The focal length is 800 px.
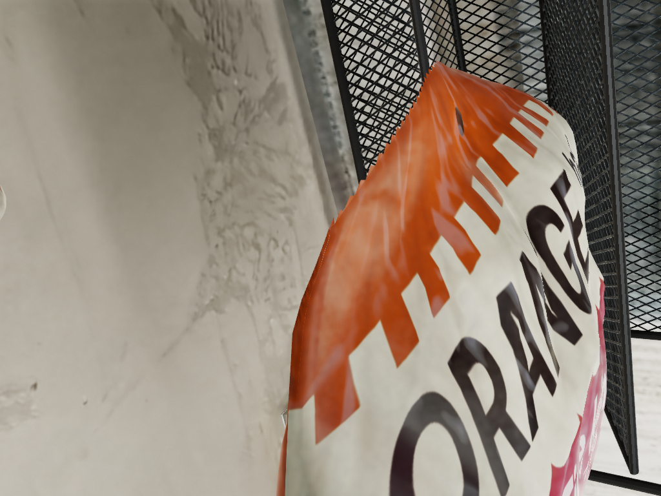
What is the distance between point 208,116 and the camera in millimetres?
372

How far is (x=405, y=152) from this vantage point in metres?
0.078

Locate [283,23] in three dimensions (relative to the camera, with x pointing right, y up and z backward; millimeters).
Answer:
(-25, 118, -421)

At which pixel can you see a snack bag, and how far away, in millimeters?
(456, 388), 81 millimeters

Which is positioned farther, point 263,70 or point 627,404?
point 263,70

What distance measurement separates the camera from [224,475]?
1.259 feet

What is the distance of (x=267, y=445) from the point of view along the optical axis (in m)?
0.413

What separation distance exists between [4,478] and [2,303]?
0.062 m

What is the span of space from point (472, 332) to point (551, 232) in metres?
0.035

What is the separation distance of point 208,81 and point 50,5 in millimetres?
90

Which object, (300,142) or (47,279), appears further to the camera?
(300,142)

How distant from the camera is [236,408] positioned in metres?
0.391

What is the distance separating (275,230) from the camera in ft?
1.368

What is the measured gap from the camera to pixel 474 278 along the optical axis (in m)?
0.090

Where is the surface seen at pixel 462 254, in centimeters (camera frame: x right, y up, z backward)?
(1.5, -0.1, -9.0)

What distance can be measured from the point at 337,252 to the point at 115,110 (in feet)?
0.942

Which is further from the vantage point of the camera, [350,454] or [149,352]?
[149,352]

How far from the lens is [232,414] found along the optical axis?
0.389 m

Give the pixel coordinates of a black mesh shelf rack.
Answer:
(621,394)
